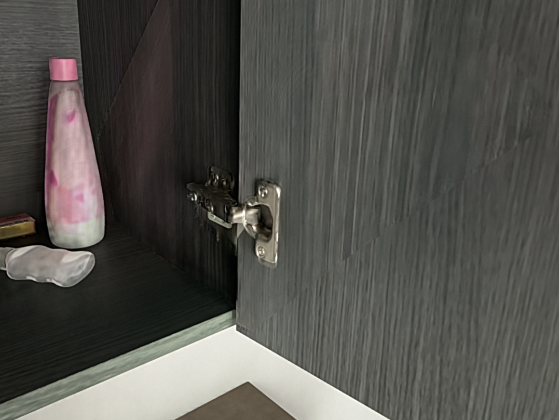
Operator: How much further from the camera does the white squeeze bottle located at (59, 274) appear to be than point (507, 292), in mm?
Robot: 177 millimeters.
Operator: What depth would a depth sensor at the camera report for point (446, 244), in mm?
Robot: 287 millimeters.
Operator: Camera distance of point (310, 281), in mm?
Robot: 363 millimeters.
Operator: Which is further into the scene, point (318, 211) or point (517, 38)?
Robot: Point (318, 211).
